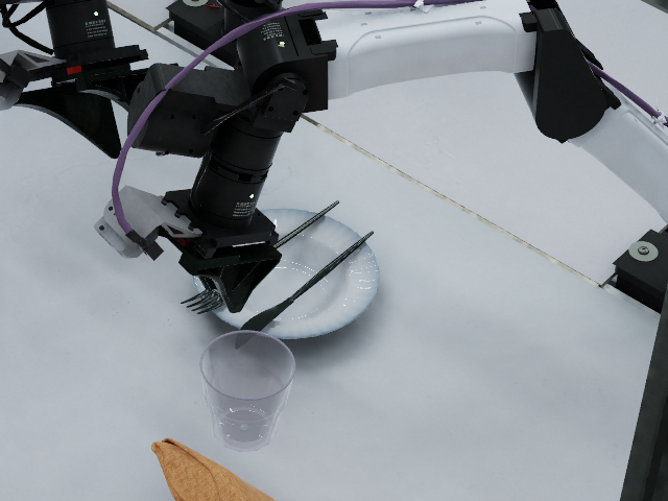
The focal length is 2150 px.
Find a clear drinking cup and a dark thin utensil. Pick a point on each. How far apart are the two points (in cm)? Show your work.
Clear drinking cup: at (255, 407), depth ≈ 189.2 cm
Dark thin utensil: at (284, 239), depth ≈ 209.7 cm
Offset across the image ≈ 15.1 cm
Depth offset = 209.7 - 189.2 = 20.5 cm
Total distance = sqrt(offset across the image^2 + depth offset^2) = sqrt(15.1^2 + 20.5^2) = 25.5 cm
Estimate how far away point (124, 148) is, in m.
1.76
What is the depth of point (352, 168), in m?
2.25
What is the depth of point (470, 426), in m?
1.99
